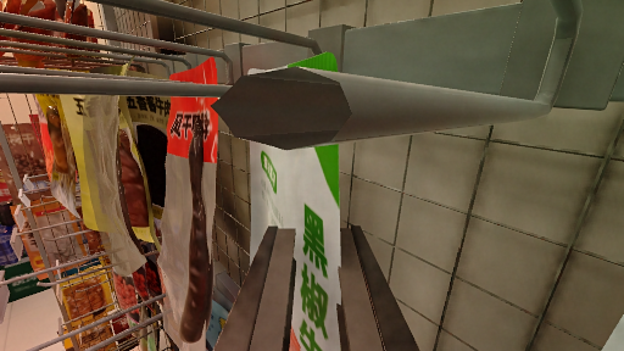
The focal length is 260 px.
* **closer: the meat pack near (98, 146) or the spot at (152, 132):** The meat pack near (98, 146)
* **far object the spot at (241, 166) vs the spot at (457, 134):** The spot at (241, 166)
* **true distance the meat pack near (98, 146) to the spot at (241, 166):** 203 mm
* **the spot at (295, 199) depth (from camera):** 121 mm
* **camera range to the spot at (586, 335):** 147 mm
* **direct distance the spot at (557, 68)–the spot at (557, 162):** 88 mm
